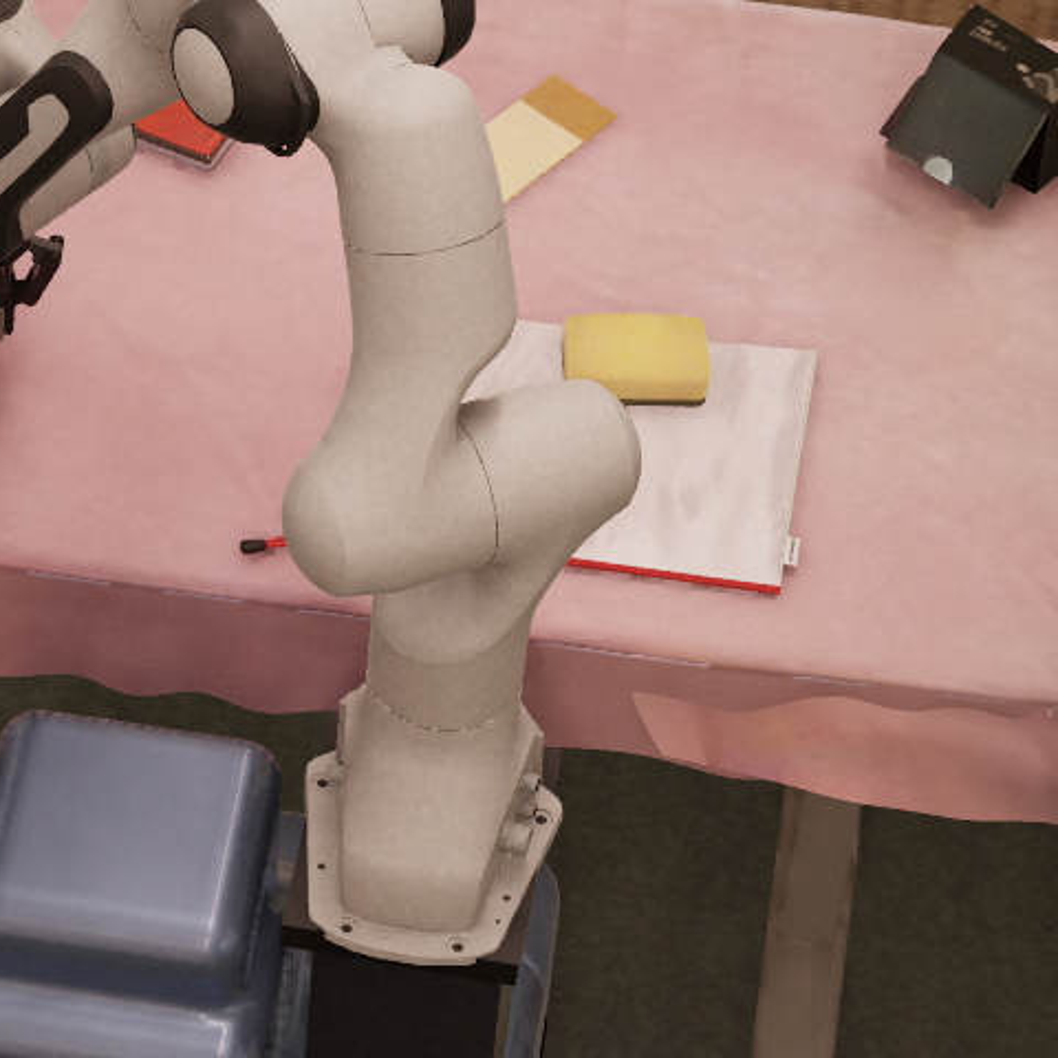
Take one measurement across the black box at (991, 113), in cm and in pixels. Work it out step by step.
True span ≈ 13.9 cm
Endpoints: (948, 184), (1036, 42)
Apparent span = √((1036 − 948)² + (184 − 42)²) = 167 px
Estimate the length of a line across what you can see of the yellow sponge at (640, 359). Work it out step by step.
True span ≈ 11.4 cm
Endpoints: (562, 356), (709, 362)
Apparent span = √((709 − 562)² + (362 − 356)²) = 147 px
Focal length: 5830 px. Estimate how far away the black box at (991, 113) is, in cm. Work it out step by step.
Distance from the camera = focal length × true span ÷ apparent span = 5830 × 13.9 ÷ 167 = 485.3 cm
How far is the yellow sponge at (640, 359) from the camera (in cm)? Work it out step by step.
Distance from the camera = focal length × true span ÷ apparent span = 5830 × 11.4 ÷ 147 = 452.1 cm
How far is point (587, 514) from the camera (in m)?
3.962
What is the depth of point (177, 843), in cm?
416.9
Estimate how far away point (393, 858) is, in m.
4.097
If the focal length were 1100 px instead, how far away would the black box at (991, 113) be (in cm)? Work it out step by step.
Distance from the camera = focal length × true span ÷ apparent span = 1100 × 13.9 ÷ 167 = 91.6 cm
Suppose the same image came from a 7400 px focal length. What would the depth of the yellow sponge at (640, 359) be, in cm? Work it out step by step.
Distance from the camera = focal length × true span ÷ apparent span = 7400 × 11.4 ÷ 147 = 573.9 cm
